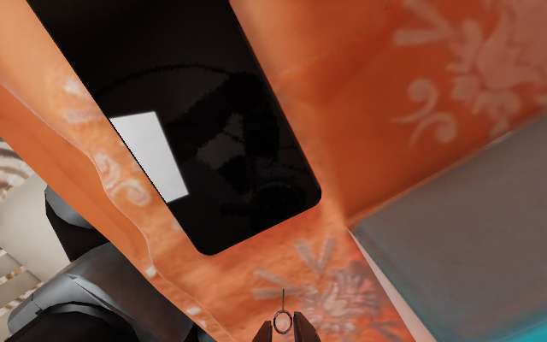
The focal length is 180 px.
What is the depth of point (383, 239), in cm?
7.7
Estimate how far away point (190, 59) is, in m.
0.075
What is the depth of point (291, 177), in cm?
8.6
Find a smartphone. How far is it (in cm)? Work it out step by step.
Pixel: (141, 73)
Opposite edges: (120, 137), (252, 47)
Span in the image = sqrt((252 - 120)^2 + (137 - 47)^2) = 160 px
Actual span ≈ 7.1 cm
Distance = focal length * actual span / span in the image = 180 * 7.1 / 160 = 8.0 cm
